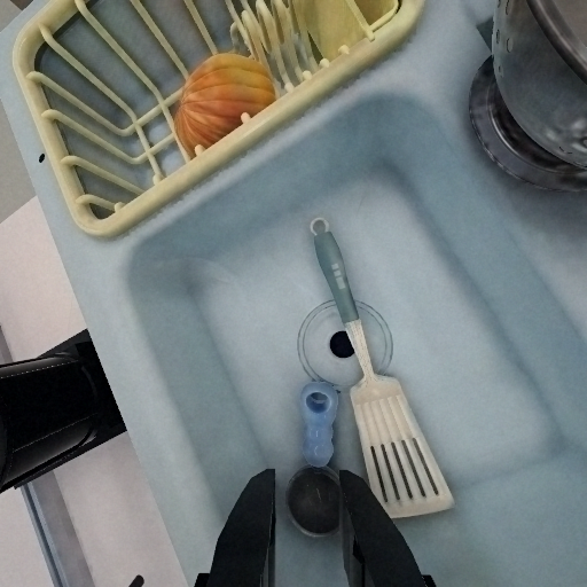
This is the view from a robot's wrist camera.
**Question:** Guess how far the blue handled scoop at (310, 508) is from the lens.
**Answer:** 6.1 inches

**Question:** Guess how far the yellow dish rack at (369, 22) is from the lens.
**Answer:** 4.4 inches

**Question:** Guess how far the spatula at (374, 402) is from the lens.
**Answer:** 6.1 inches

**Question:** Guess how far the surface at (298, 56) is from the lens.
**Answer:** 6.4 inches

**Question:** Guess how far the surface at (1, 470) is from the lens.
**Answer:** 6.1 inches

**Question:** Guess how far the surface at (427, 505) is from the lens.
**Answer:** 5.1 inches

